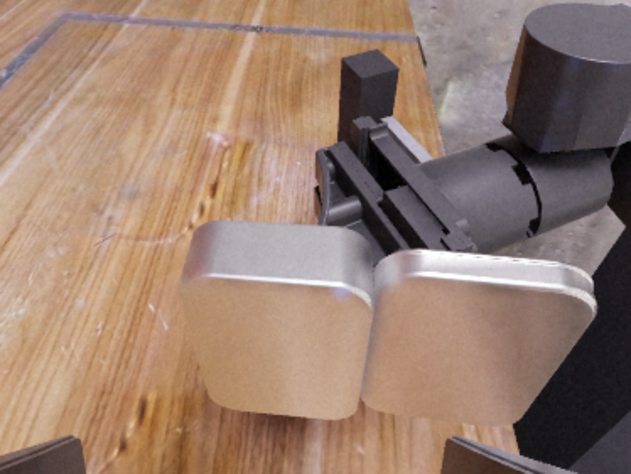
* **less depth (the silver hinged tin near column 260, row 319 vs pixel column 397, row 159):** the silver hinged tin near column 260, row 319
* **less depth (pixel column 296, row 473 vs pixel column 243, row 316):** pixel column 243, row 316
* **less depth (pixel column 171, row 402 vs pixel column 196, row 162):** pixel column 171, row 402
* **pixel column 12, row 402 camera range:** 0.30 m
